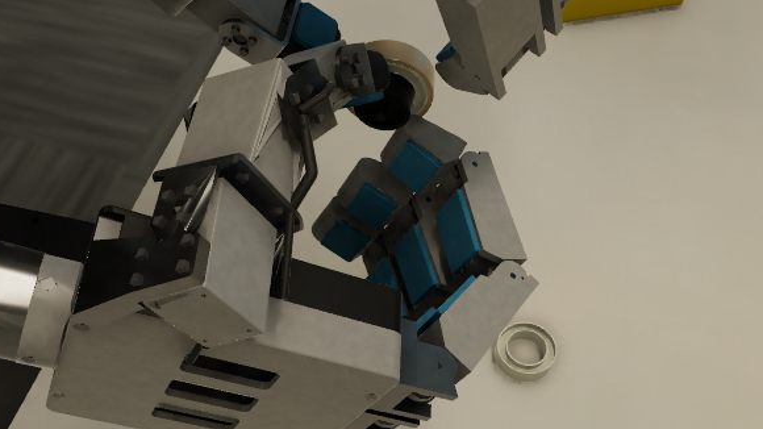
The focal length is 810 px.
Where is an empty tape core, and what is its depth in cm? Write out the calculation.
Location: (505, 337)
Edge pixels: (516, 380), (535, 323)
Apparent size = √((535 − 516)² + (380 − 323)²) = 60 px
Actual size ≈ 4.2 cm
Depth = focal length × actual size ÷ apparent size = 810 × 4.2 ÷ 60 = 56.7 cm
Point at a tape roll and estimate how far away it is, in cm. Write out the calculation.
Location: (404, 61)
Edge pixels: (388, 39), (431, 103)
Apparent size = √((431 − 388)² + (103 − 39)²) = 77 px
Actual size ≈ 3.3 cm
Depth = focal length × actual size ÷ apparent size = 810 × 3.3 ÷ 77 = 34.7 cm
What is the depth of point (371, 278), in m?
0.413
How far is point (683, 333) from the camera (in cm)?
55.2
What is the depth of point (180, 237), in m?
0.230
